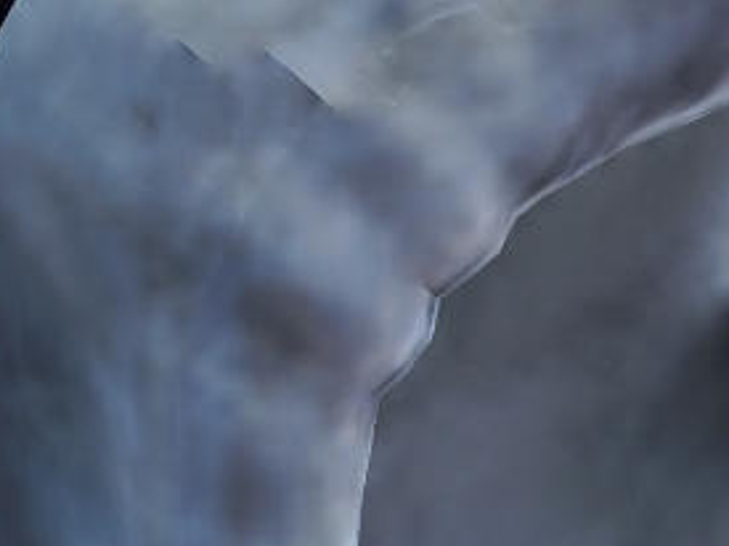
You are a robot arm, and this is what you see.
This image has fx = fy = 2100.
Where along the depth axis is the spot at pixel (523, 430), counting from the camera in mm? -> 260 mm
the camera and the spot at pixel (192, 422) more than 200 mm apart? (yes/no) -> no
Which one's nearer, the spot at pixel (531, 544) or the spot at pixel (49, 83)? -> the spot at pixel (49, 83)
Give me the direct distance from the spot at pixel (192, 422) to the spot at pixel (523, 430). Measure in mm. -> 133 mm
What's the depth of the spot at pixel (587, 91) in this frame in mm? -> 136 mm
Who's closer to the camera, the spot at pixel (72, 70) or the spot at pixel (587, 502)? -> the spot at pixel (72, 70)
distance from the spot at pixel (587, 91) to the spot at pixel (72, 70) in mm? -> 34 mm
